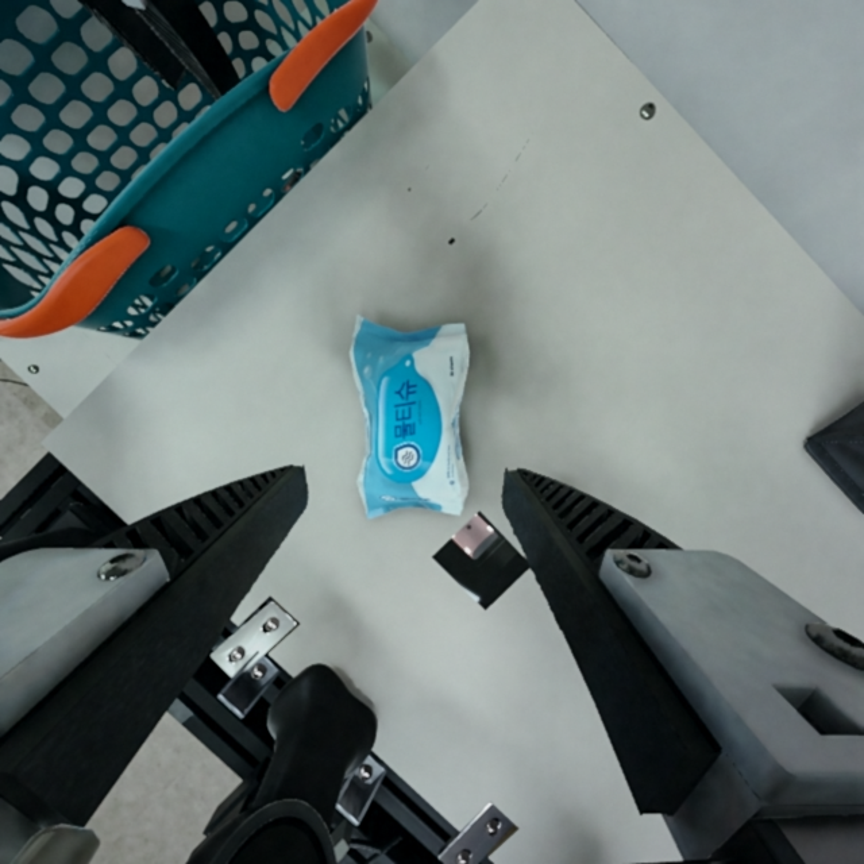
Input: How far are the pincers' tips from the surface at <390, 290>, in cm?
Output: about 18.1 centimeters
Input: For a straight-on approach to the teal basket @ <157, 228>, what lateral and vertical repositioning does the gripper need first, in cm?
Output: left 17.6 centimeters, up 14.1 centimeters
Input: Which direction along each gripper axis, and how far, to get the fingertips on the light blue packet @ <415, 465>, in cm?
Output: right 0.3 centimeters, down 1.1 centimeters, forward 4.4 centimeters
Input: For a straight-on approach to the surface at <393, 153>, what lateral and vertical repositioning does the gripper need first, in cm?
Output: left 1.5 centimeters, up 22.1 centimeters
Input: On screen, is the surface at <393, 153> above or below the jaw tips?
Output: above
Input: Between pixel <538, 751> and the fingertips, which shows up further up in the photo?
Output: the fingertips
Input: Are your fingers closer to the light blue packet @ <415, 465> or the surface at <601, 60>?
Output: the light blue packet @ <415, 465>
